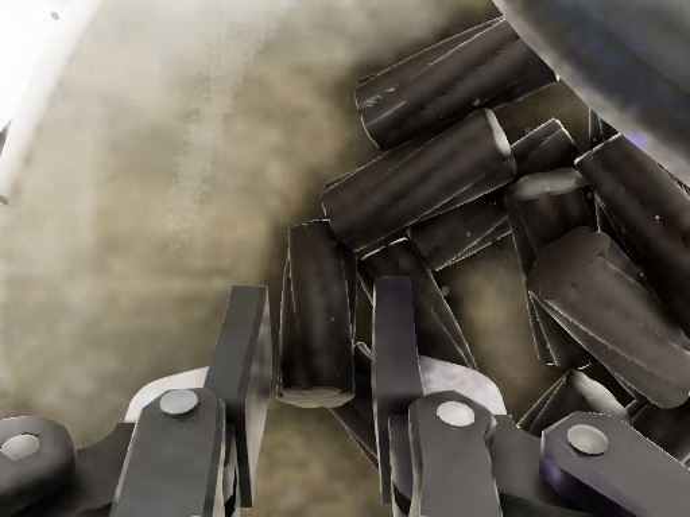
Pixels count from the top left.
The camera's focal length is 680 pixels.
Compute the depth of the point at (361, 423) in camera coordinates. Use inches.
5.7in
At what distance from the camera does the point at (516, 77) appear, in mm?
126mm
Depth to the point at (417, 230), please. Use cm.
14.3cm
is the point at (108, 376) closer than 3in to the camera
no
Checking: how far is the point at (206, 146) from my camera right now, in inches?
5.2in
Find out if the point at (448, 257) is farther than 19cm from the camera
no
